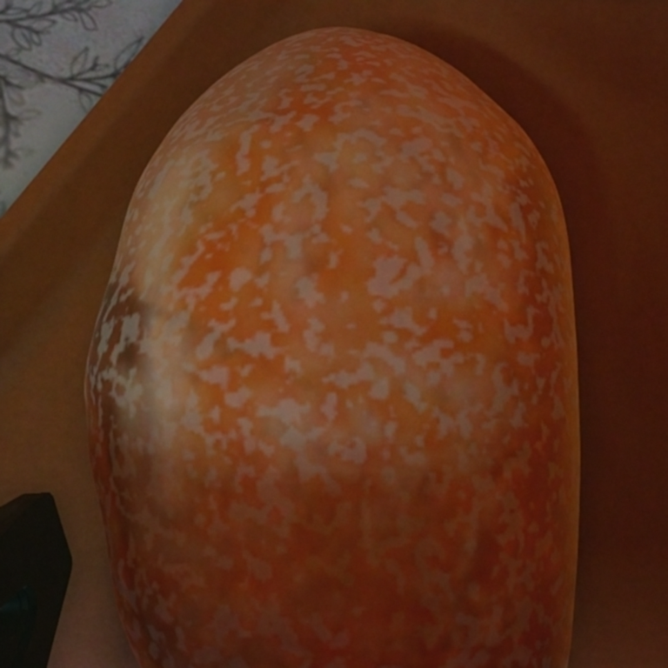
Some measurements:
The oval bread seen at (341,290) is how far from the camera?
It's 2.8 inches away.
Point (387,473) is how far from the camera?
It's 2.7 inches away.
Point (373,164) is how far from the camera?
It's 3.0 inches away.
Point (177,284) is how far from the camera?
It's 3.0 inches away.
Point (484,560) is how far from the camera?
It's 2.8 inches away.
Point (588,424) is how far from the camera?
It's 4.7 inches away.
